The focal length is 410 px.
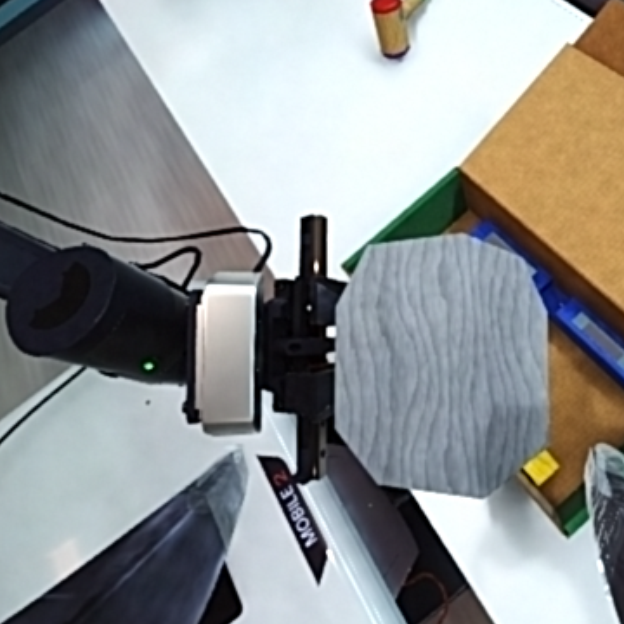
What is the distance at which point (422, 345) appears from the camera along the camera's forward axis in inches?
5.35

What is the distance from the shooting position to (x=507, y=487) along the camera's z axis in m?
0.360

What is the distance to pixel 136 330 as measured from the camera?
26.0cm

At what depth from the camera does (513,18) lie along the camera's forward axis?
50.4 centimetres

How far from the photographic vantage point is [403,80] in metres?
0.566

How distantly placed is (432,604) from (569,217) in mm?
930

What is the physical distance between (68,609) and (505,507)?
0.384 m

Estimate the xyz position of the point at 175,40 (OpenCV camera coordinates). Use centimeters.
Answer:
(-20.5, -50.0, 83.6)

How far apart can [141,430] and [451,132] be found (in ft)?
1.790

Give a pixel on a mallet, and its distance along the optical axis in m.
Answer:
(389,11), 0.521 m

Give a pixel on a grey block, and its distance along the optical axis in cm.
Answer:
(430, 323), 13.5 cm

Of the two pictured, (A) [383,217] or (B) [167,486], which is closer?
(A) [383,217]

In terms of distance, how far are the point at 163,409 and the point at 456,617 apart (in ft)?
2.974

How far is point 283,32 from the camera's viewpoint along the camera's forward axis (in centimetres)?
71.5

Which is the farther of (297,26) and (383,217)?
(297,26)

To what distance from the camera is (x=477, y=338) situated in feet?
0.424

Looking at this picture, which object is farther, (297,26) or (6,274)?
(297,26)

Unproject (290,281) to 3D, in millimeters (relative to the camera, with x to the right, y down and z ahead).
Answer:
(-2, -22, 286)

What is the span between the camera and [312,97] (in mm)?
638
